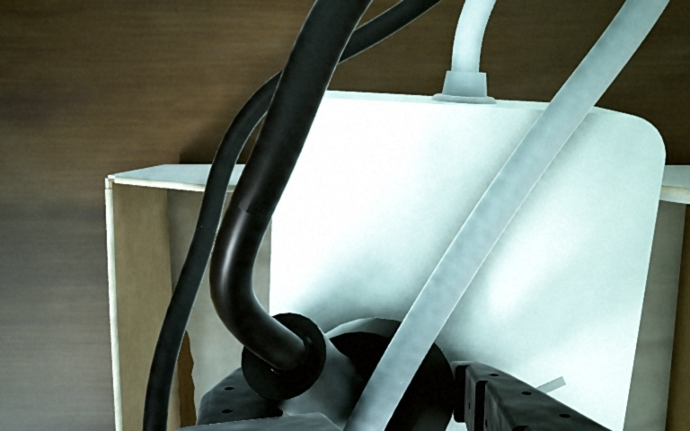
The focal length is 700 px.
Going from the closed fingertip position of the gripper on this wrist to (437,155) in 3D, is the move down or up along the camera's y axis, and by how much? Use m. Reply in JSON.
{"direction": "up", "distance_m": 0.044}

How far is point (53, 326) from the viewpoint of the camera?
0.789 ft

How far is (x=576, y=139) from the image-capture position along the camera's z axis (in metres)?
0.133

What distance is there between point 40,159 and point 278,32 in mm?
89

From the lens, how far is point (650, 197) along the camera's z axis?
135 mm

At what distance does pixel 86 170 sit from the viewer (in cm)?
23.1

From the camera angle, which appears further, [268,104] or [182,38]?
[182,38]

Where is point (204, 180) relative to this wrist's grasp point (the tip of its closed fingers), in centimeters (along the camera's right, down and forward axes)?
(-3.9, -4.1, 2.7)

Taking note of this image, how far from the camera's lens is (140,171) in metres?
0.187

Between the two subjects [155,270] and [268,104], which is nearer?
[268,104]

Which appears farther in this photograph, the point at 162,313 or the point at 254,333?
the point at 162,313

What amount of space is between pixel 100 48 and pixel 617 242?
16.8 centimetres

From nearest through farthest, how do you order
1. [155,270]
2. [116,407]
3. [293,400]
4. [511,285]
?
[293,400] → [511,285] → [116,407] → [155,270]

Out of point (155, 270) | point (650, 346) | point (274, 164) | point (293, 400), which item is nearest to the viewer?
point (274, 164)

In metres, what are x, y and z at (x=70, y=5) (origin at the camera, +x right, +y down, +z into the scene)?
(-0.087, -0.066, 0.222)

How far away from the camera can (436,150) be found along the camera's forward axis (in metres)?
0.134

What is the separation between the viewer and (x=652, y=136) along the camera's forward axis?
0.133 m

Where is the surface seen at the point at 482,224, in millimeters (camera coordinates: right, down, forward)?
(22, 2, 113)

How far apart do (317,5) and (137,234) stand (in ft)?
0.413

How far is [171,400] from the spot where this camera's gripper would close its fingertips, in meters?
0.107

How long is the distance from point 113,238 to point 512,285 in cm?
9.4

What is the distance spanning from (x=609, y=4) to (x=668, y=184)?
0.076m

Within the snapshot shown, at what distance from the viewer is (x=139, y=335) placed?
192 millimetres

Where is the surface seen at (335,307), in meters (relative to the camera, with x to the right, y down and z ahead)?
(-0.002, 0.019, 0.142)

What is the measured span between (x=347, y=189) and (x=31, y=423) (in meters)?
0.174

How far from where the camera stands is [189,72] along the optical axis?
0.738ft

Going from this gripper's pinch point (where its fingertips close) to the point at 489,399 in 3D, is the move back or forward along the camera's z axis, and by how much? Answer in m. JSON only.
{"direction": "back", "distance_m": 0.024}
